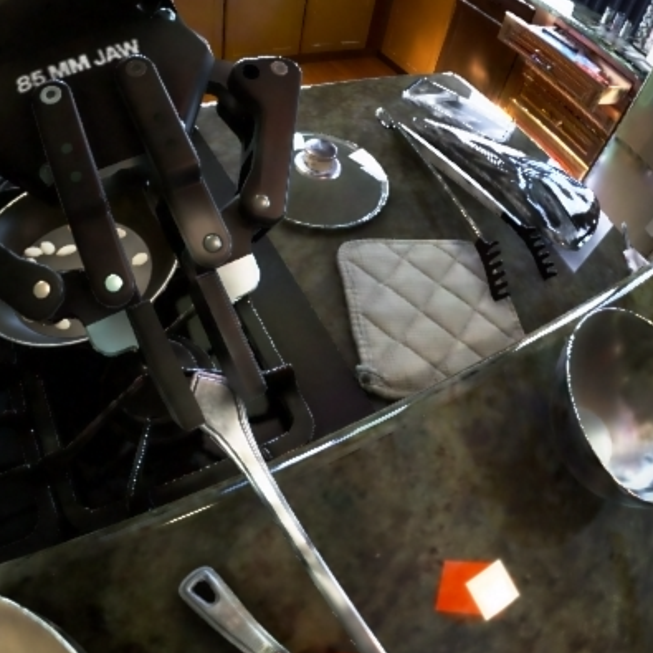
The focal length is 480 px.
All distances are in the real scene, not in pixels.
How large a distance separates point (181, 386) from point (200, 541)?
125mm

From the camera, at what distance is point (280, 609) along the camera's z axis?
0.200 m

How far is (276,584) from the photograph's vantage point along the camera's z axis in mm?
206

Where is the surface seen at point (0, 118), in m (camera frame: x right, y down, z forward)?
(-0.090, -0.061, 0.106)

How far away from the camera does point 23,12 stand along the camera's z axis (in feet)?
0.309

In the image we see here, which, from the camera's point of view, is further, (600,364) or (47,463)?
(47,463)

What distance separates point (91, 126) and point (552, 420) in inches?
10.03

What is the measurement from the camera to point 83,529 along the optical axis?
316 mm

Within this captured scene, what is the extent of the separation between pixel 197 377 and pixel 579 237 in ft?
2.125

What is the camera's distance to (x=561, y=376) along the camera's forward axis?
0.237m

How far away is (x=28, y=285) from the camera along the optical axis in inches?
4.18

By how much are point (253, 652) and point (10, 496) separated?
29.7 centimetres

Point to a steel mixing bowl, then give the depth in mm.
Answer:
[629, 407], 286 mm

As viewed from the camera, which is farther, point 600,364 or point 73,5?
point 600,364

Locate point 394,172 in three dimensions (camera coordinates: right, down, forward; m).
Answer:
(0.098, -0.214, 0.652)

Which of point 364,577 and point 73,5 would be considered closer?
point 73,5

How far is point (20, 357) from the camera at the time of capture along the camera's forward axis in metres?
0.353

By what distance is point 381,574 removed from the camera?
0.218 m
